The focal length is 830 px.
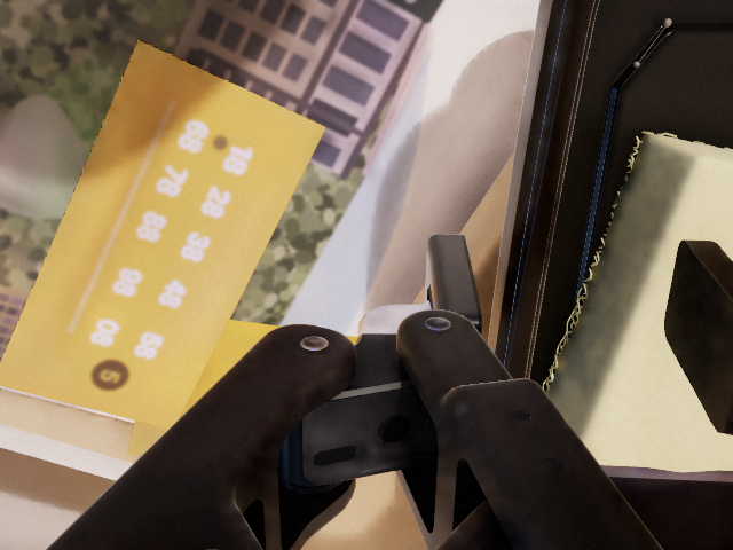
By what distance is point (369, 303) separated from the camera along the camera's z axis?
0.805 ft

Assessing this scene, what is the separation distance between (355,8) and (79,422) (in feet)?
0.454

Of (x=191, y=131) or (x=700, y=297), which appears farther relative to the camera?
(x=191, y=131)

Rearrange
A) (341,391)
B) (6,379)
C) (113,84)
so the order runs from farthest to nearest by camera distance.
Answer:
(6,379), (113,84), (341,391)

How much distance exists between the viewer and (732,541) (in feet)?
0.282

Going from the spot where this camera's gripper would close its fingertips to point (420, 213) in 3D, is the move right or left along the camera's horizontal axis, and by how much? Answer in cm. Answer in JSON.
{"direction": "left", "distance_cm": 2.5}

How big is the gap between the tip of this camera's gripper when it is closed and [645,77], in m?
0.062

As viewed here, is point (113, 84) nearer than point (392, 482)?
Yes

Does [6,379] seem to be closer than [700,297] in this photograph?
No

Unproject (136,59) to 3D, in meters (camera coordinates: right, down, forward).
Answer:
(-0.054, -0.051, 0.196)

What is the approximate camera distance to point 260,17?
0.661ft

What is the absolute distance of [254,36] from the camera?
20.3 cm

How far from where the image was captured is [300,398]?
10.8 centimetres

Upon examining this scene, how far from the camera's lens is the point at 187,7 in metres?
0.195

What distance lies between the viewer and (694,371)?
15.1cm

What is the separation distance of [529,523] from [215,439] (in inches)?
1.50

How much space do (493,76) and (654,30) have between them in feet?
0.146

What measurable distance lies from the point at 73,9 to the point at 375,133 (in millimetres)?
80

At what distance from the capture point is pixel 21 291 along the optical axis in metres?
0.213

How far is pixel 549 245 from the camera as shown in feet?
0.545

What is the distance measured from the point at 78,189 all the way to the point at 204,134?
3.4cm

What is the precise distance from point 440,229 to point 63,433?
12.4 centimetres

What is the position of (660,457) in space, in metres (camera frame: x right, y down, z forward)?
(0.080, 0.049, 0.225)

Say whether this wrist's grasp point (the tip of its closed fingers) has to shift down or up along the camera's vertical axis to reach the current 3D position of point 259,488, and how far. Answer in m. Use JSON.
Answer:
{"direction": "down", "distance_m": 0.026}

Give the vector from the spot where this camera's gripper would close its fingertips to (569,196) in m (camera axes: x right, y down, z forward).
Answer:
(0.011, -0.020, 0.041)

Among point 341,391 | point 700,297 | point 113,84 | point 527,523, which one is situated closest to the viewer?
point 527,523

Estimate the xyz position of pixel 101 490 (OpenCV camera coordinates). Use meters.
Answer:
(-0.135, 0.110, 0.421)
